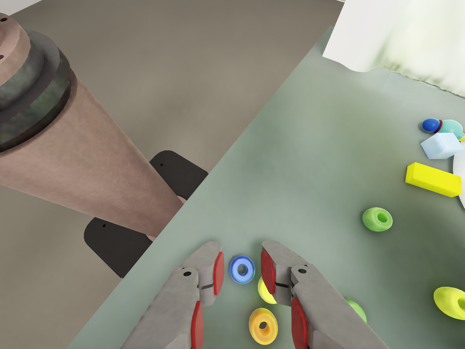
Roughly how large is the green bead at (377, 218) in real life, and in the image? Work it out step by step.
True size ≈ 2.8 cm
Edges: (377, 207), (377, 231)
Apparent size = 231 - 207 = 24 px
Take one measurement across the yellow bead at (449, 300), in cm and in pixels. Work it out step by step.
True size ≈ 2.7 cm
Edges: (449, 287), (449, 315)
Apparent size = 315 - 287 = 28 px
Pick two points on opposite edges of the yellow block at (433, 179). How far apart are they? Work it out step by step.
True size ≈ 3.0 cm
Edges: (430, 190), (437, 169)
Apparent size = √((437 - 430)² + (190 - 169)²) = 22 px
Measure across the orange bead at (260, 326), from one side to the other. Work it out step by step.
True size ≈ 2.8 cm
Edges: (248, 326), (277, 326)
Apparent size = 277 - 248 = 29 px
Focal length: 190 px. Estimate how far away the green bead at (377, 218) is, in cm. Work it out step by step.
Depth = focal length · true size / apparent size = 190 · 2.8 / 24 = 22.2 cm
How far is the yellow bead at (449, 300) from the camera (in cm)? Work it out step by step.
Depth = focal length · true size / apparent size = 190 · 2.7 / 28 = 18.3 cm
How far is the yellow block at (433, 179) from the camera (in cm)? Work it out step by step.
Depth = focal length · true size / apparent size = 190 · 3.0 / 22 = 25.9 cm
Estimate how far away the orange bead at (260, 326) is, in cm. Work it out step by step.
Depth = focal length · true size / apparent size = 190 · 2.8 / 29 = 18.3 cm
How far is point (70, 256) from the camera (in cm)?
91.9
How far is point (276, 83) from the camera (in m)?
1.404
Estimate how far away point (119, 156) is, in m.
0.294
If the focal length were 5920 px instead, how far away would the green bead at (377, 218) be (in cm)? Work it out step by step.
Depth = focal length · true size / apparent size = 5920 · 2.8 / 24 = 690.7 cm
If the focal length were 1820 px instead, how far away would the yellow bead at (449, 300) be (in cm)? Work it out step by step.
Depth = focal length · true size / apparent size = 1820 · 2.7 / 28 = 175.5 cm
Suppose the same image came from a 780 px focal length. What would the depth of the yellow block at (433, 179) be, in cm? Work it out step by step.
Depth = focal length · true size / apparent size = 780 · 3.0 / 22 = 106.4 cm
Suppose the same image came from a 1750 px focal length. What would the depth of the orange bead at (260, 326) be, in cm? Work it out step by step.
Depth = focal length · true size / apparent size = 1750 · 2.8 / 29 = 169.0 cm
